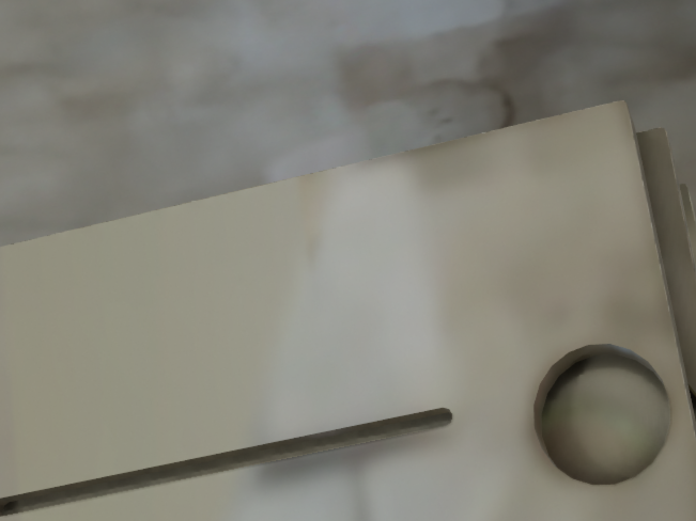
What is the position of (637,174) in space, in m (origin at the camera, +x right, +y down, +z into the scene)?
(0.073, -0.022, 0.415)

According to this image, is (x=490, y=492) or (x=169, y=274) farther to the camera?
(x=169, y=274)

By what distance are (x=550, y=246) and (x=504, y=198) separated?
0.018 m

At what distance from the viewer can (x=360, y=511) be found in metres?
0.410

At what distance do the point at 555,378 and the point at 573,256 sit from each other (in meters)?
0.031

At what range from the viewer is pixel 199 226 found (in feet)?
1.463

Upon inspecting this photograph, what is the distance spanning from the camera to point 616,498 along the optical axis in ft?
1.289

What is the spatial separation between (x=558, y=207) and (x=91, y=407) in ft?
0.438

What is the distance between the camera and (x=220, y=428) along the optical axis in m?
0.427

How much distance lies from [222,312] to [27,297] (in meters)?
0.057

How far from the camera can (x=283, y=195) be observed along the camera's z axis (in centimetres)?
44.2

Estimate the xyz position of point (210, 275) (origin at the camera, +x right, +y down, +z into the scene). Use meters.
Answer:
(-0.037, 0.004, 0.441)

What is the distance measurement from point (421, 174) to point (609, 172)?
4.9cm

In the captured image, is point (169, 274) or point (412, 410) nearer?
point (412, 410)

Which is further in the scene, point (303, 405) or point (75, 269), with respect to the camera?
point (75, 269)

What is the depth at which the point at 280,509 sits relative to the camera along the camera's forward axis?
16.37 inches

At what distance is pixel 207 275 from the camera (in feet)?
1.447

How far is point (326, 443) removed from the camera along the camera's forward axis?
1.391 ft

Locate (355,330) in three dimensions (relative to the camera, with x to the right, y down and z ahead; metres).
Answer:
(0.002, 0.018, 0.424)

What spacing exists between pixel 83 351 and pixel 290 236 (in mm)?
64

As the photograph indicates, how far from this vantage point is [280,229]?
43.9 cm
